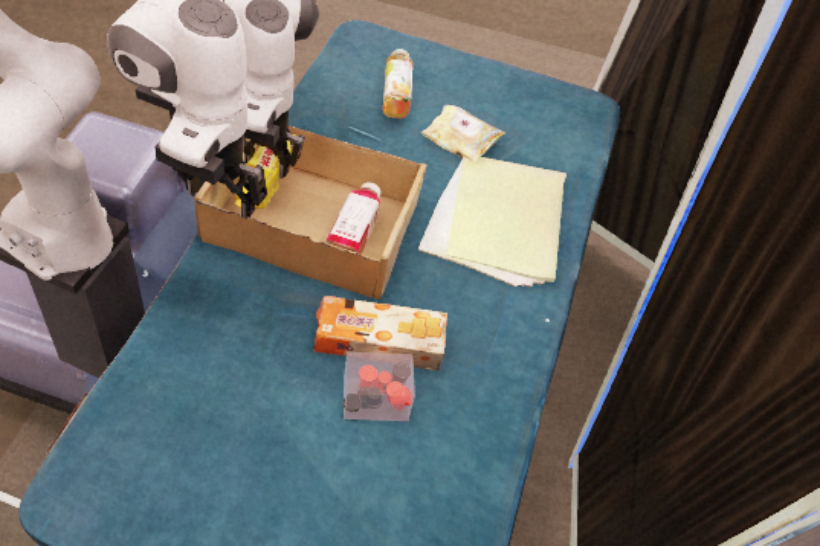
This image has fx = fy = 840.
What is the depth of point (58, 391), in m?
1.964
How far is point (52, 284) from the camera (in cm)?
156.0
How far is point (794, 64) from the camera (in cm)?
110.3
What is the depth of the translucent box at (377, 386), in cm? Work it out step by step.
True size ≈ 11.1 cm
Edges: (343, 386), (413, 386)
Apparent size = 413 - 343 = 70 px
Depth = focal length · true size / apparent size = 840 · 11.1 / 70 = 133.2 cm
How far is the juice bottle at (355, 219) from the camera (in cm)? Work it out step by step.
True size ≈ 7.0 cm
Edges: (340, 212), (373, 227)
Apparent size = √((373 - 340)² + (227 - 212)²) = 36 px
Depth = focal length · true size / apparent size = 840 · 7.0 / 36 = 163.3 cm
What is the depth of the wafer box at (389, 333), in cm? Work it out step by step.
True size ≈ 21.8 cm
Edges: (317, 323), (444, 342)
Apparent size = √((444 - 317)² + (342 - 323)²) = 128 px
Depth = focal length · true size / apparent size = 840 · 21.8 / 128 = 143.1 cm
